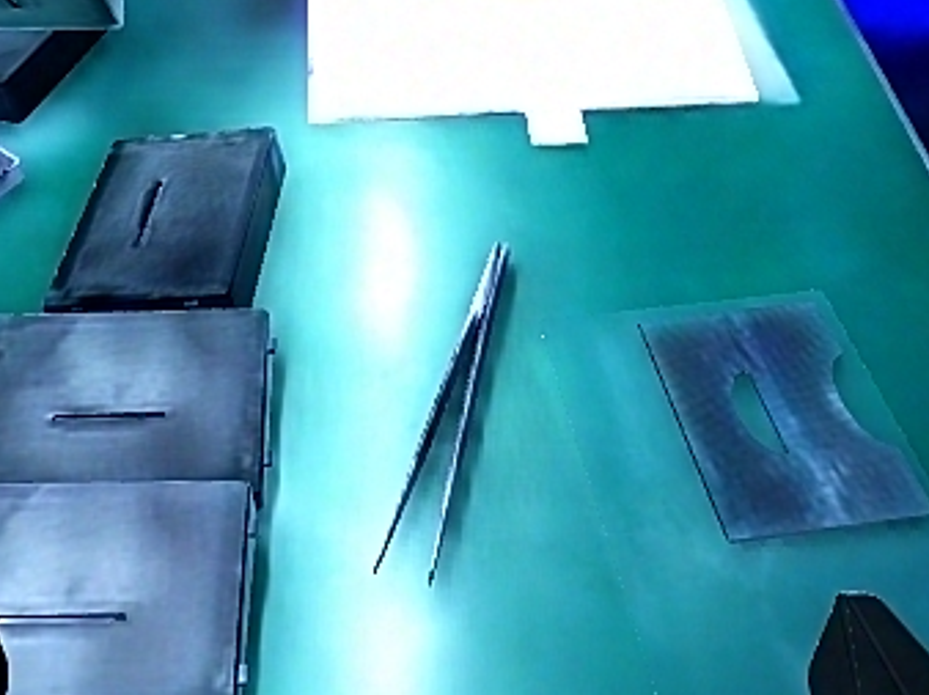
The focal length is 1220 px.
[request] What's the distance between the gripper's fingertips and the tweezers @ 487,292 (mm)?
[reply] 239 mm.
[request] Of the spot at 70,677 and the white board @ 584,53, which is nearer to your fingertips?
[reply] The spot at 70,677.
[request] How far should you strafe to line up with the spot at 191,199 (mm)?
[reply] 61 mm left.
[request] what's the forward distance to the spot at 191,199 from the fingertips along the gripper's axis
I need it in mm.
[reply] 225 mm.
